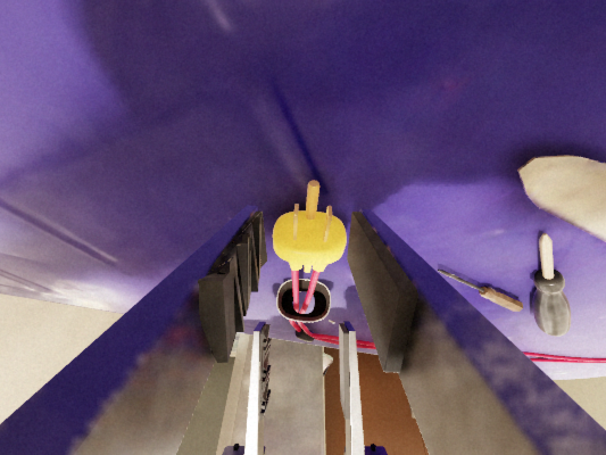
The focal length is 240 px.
- Tell me how far into the scene the ring at (321, 305) sits, measured from the camera. (Unit: mm) Format: JSON
- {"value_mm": 165}
- Tell me which of the black handled screwdriver at (554, 313) and the yellow plug at (299, 241) is more distant from the lens. Format: JSON
- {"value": "black handled screwdriver"}
- Is the wooden handled knife at (548, 183) more than 50 mm from where the picture was taken? Format: JSON
- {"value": true}
- So how far away from us is the thin brown handled screwdriver at (512, 302) in this picture in mm? Format: JSON
- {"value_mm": 162}
- Can you tell how far the point at (168, 72) is from the camera in mm? Format: JSON
- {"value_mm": 73}
- The point at (313, 369) vs the point at (424, 76): is the first one farther from the camera? Format: JSON
- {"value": true}
- How much is the distance from the point at (450, 238) to the point at (468, 83) in mm? Format: JSON
- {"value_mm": 78}
